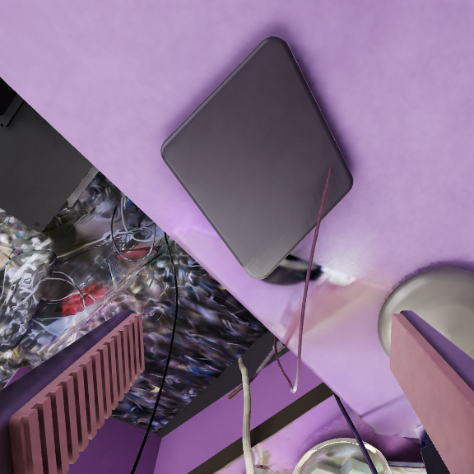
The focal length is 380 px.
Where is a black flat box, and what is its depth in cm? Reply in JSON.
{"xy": [251, 123], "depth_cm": 18.3}
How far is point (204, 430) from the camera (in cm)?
166.9
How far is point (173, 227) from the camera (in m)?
0.215
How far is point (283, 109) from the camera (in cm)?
18.1
